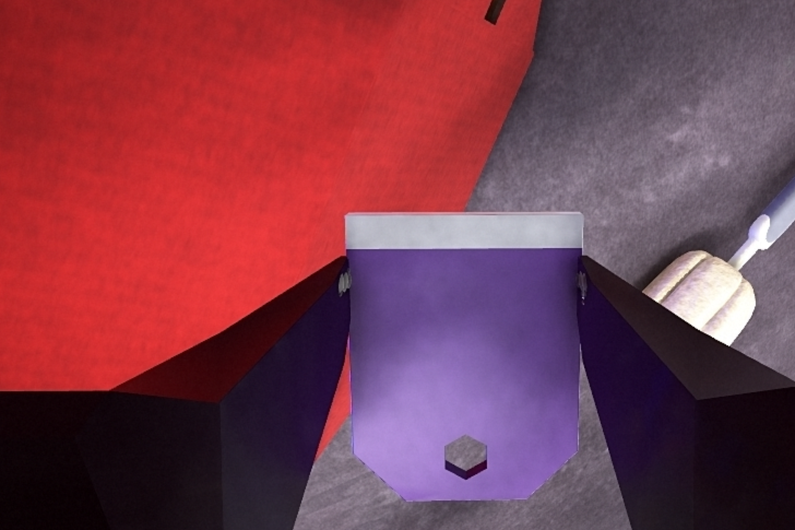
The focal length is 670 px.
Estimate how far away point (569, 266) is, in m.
0.136
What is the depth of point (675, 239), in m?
0.385
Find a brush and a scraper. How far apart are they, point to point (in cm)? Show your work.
Brush: at (708, 277), depth ≈ 35.5 cm
Scraper: at (453, 345), depth ≈ 13.8 cm
Gap across the image ≈ 12.6 cm
Depth gap = 35.5 − 13.8 = 21.7 cm
Total distance = √(gap across the image² + depth gap²) = √(12.6² + 21.7²) = 25.1 cm
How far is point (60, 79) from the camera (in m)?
0.152
